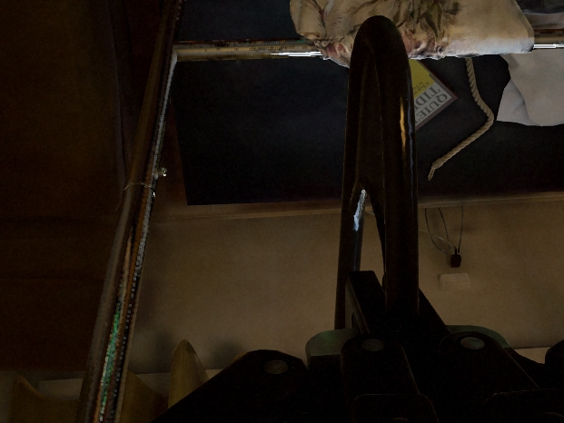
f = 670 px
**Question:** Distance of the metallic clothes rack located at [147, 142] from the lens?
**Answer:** 57 centimeters

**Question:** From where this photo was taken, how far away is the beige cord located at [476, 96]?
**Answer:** 123 centimeters

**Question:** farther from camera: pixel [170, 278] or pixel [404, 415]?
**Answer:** Pixel [170, 278]

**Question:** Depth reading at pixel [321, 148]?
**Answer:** 131 centimeters

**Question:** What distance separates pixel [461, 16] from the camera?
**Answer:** 71 centimeters

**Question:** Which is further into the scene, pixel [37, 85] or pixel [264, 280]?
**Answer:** Pixel [264, 280]

